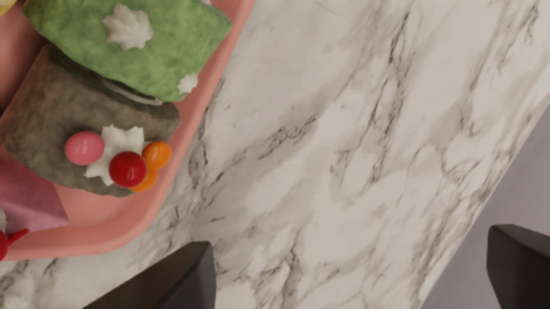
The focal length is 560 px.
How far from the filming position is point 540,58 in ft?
1.416

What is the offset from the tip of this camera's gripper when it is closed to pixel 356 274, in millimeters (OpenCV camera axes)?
(51, 76, 345)

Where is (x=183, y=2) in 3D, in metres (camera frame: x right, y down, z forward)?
(-0.029, -0.048, 0.176)

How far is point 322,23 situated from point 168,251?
14.6 centimetres

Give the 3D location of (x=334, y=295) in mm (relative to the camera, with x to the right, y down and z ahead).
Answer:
(48, 114, 452)

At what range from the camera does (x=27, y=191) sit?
0.209m

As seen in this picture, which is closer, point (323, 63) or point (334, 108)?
point (323, 63)

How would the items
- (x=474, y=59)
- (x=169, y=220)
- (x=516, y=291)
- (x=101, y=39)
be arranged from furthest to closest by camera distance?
(x=474, y=59) > (x=169, y=220) > (x=101, y=39) > (x=516, y=291)

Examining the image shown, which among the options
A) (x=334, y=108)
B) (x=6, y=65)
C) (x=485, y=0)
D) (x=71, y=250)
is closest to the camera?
(x=6, y=65)

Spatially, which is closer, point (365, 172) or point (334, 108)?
point (334, 108)

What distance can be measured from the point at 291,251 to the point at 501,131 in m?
0.213

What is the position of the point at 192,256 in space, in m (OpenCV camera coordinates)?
(-0.014, 0.018, 0.096)

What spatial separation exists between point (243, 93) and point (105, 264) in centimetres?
11.0

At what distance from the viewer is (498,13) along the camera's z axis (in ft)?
1.191

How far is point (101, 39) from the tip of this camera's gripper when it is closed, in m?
0.107

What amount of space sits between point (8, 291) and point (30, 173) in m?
0.069

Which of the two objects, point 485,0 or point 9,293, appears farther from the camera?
point 485,0

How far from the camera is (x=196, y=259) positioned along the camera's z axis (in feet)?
0.309

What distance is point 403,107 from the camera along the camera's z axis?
0.359 metres

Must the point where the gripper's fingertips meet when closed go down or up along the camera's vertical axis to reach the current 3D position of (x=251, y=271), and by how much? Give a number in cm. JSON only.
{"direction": "down", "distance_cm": 5.6}

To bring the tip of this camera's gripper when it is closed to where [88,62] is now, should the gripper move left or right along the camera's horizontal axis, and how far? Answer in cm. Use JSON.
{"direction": "left", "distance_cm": 7.2}

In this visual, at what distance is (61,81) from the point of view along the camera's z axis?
178 mm

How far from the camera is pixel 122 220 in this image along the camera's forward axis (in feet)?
0.855

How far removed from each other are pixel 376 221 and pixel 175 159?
217mm

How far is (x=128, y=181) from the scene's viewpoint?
18.3 centimetres

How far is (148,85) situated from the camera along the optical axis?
18.6cm

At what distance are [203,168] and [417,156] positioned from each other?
184 mm
